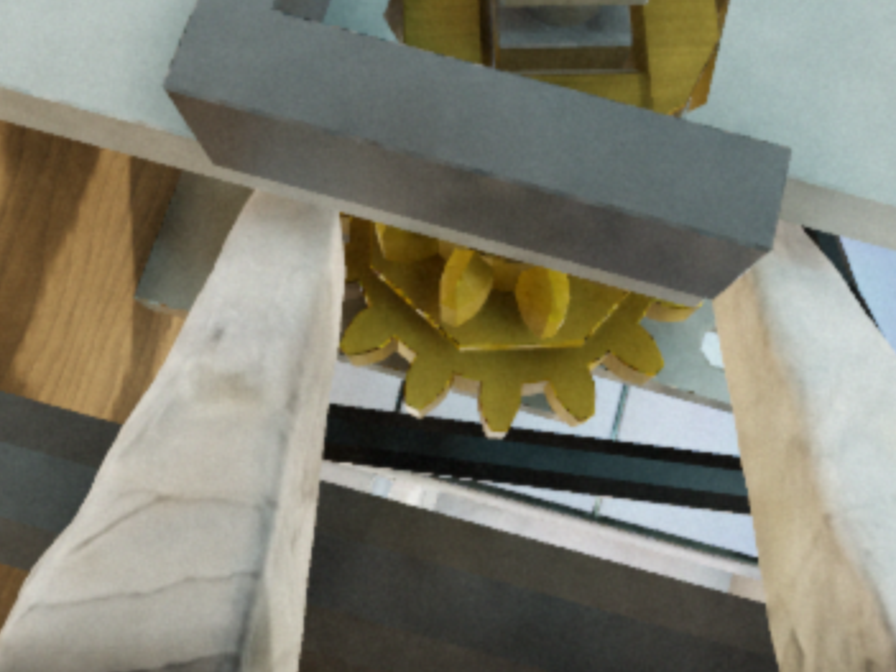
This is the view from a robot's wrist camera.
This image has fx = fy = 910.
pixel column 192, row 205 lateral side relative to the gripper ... left
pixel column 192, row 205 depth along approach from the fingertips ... 4.4 centimeters
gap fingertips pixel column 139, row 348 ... 10.1 centimeters
